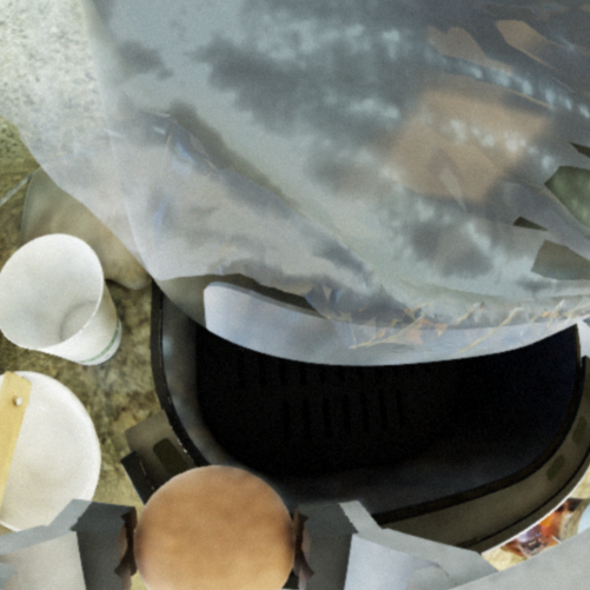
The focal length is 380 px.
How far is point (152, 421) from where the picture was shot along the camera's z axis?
0.424 ft

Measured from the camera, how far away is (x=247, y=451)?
249 mm

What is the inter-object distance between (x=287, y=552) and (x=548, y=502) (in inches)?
6.20

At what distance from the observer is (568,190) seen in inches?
3.12

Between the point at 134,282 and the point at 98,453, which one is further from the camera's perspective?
the point at 134,282

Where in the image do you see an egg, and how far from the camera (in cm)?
[225, 522], 6.1 cm

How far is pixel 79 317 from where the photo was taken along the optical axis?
0.312 metres

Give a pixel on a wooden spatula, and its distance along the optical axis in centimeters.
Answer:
(11, 386), 22.2 centimeters

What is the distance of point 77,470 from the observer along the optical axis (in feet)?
0.854

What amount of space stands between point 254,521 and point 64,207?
384 millimetres

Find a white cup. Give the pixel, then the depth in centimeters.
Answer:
[77,305], 31.6 centimeters

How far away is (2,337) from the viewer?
11.56 inches

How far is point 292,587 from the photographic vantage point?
0.370 ft

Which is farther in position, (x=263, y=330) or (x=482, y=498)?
(x=482, y=498)

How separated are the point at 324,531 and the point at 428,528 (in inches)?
3.85

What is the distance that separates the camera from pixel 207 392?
0.259 metres

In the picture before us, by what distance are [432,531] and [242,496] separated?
111 mm

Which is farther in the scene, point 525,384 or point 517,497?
point 525,384

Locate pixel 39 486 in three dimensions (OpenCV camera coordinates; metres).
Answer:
(-0.209, 0.169, 0.242)

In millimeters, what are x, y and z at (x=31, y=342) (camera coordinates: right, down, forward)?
(-195, 38, 235)
